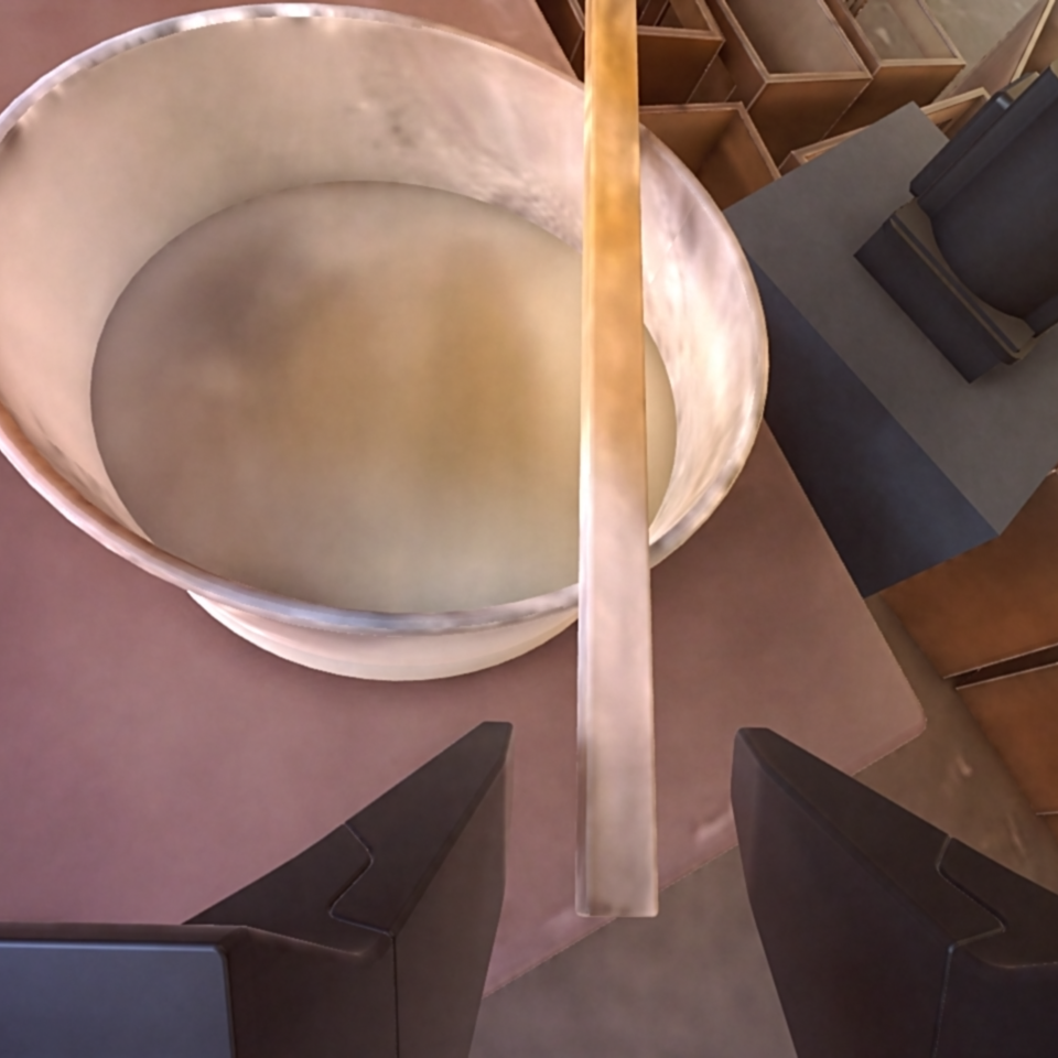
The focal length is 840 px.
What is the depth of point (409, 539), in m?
0.159
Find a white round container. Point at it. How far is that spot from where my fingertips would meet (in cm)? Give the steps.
Where the fingertips would meet: at (622, 764), depth ≈ 11.0 cm
White round container: at (364, 209), depth ≈ 18.4 cm
Ahead = object depth - fingertip depth = 18.4 - 11.0 = 7.4 cm
Right of the fingertips ≈ -5.3 cm
Down from the fingertips ≈ -10.1 cm
Total distance = √(ahead² + right² + down²) = √(7.4² + (-5.3)² + (-10.1)²) = 13.6 cm
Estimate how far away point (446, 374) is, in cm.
17.5
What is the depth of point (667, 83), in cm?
65.0
